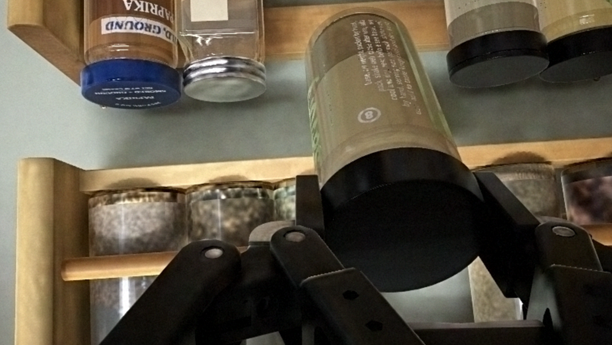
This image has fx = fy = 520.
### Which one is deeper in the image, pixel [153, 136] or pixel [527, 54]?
Farther: pixel [153, 136]

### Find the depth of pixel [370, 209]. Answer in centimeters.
Approximately 14.1 centimeters.

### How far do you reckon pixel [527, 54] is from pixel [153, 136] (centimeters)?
It comes to 21.4 centimeters.

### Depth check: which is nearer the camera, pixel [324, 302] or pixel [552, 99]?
Pixel [324, 302] is nearer the lens.

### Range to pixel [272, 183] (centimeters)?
Its depth is about 27.0 centimeters.

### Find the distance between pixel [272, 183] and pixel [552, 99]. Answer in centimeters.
Estimated: 18.8 centimeters.

